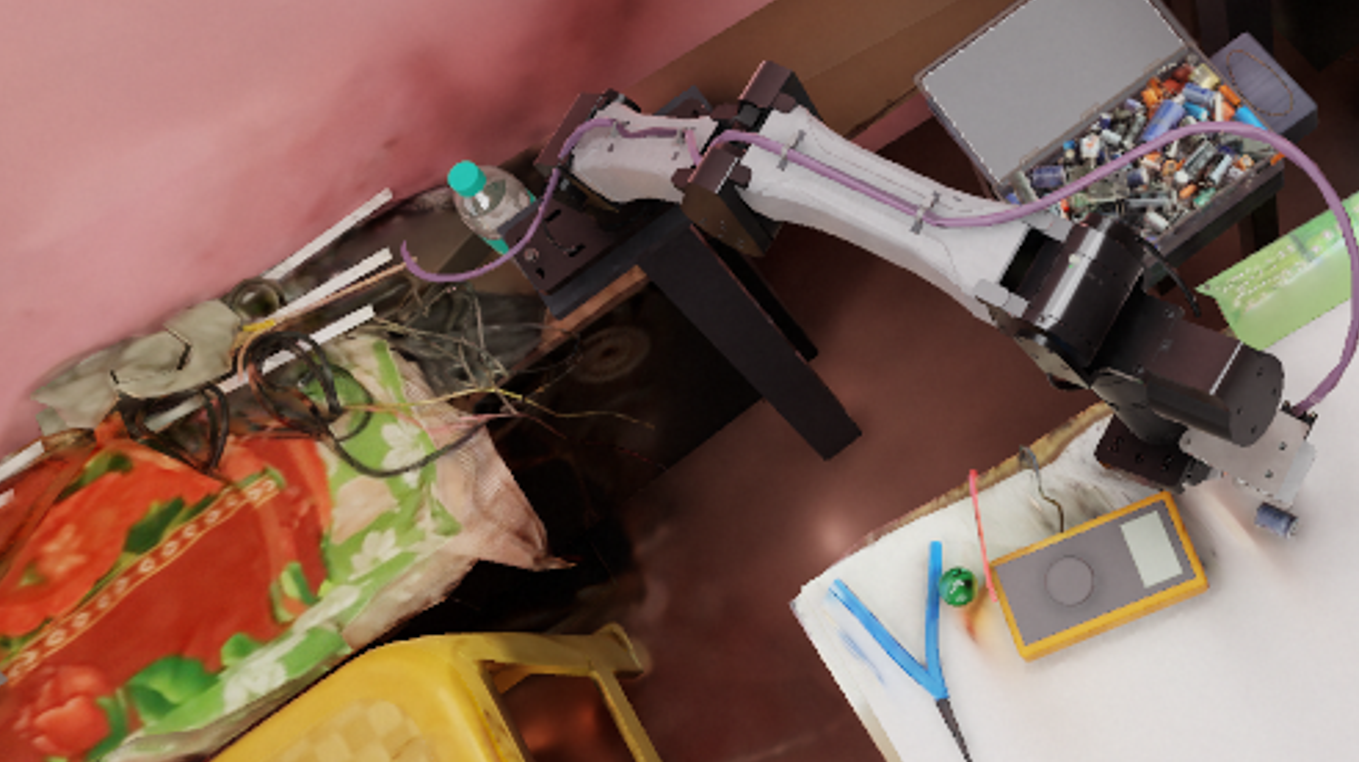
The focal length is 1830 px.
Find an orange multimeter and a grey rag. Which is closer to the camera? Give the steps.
Orange multimeter: pixel (1056, 597), depth ≈ 121.7 cm
Grey rag: pixel (98, 398), depth ≈ 183.5 cm
Comparison: 121.7 < 183.5
Closer: orange multimeter
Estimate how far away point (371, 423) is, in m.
1.81
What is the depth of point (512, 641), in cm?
188.5
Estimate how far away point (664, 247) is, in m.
1.59
